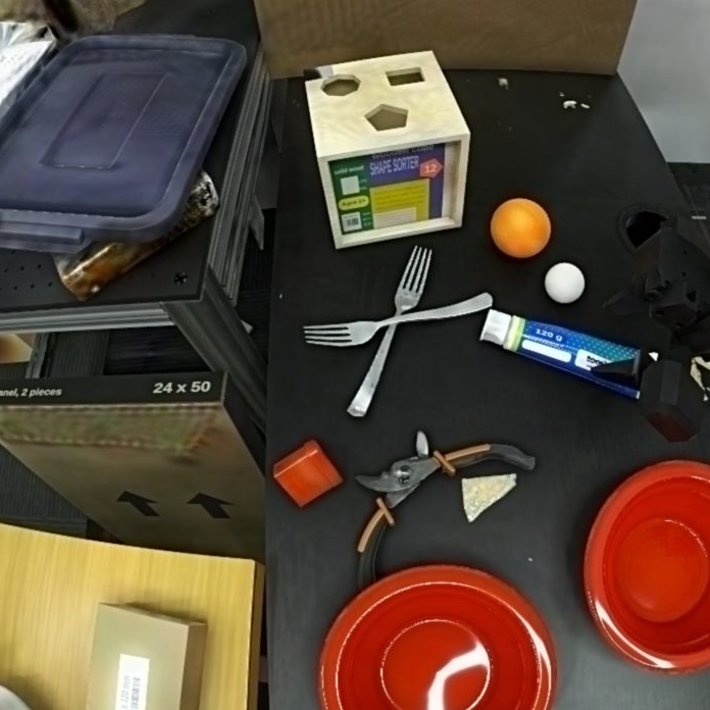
- Work out how far the orange red wedge block located at (x=310, y=478) is from the camera's viewpoint. Use inches.
- Depth: 17.9 inches.
- Looking at the orange red wedge block located at (x=310, y=478), how wide is it? Use inches.
- It's about 1.8 inches across.
- What distance separates the dark bin lid located at (x=120, y=119) from the camera? Use inches.
- Around 20.7 inches.
